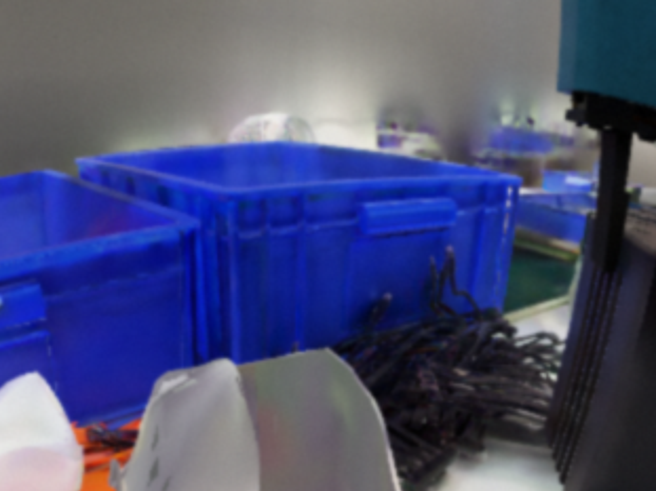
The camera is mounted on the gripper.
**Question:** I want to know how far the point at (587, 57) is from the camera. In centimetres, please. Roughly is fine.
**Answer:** 23 centimeters.

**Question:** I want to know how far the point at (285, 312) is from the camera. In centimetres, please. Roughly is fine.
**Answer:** 47 centimeters.

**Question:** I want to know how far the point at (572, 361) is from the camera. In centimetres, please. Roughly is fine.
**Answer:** 31 centimeters.

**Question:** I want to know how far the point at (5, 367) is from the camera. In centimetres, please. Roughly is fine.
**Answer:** 34 centimeters.

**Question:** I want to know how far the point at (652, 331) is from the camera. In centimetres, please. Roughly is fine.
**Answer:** 22 centimeters.

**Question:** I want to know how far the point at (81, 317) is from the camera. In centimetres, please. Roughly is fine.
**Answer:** 37 centimeters.

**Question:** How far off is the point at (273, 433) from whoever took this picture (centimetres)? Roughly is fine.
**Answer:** 23 centimeters.

